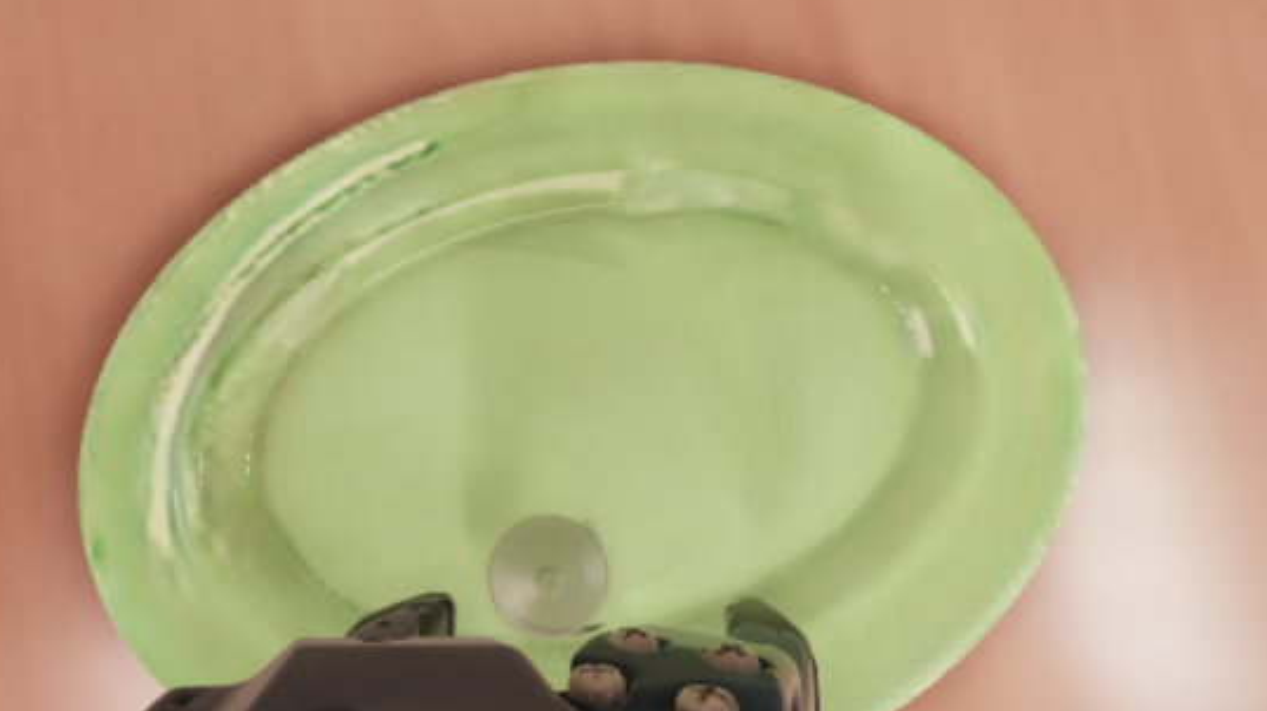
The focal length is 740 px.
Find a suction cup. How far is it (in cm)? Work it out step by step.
Pixel: (559, 556)
Edges: (547, 516), (547, 639)
Size in pixels = 639 - 516 = 123 px
Physical size ≈ 2.7 cm
Depth = focal length × physical size / size in pixels = 740 × 2.7 / 123 = 16.2 cm
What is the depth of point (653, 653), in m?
0.072
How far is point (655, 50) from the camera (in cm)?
18.8
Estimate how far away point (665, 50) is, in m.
0.188
